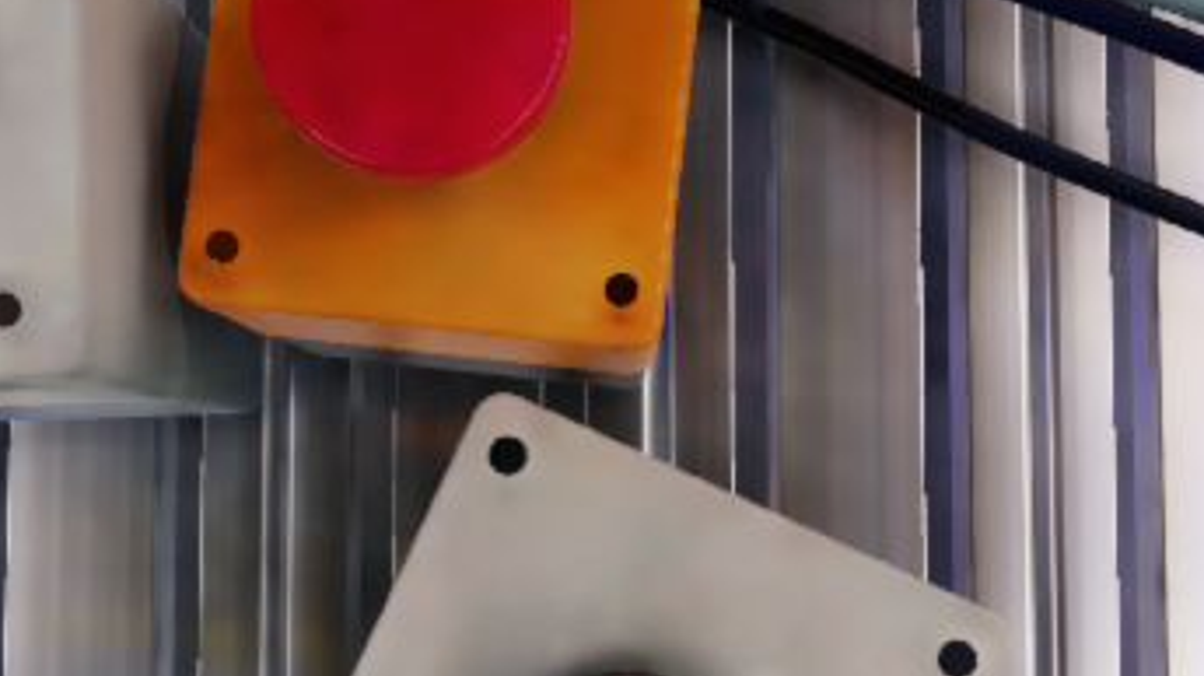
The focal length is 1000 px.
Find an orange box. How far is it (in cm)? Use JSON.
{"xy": [414, 155], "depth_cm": 12.1}
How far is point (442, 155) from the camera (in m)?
0.12
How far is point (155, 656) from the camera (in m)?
0.21
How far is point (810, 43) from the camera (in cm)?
20.5
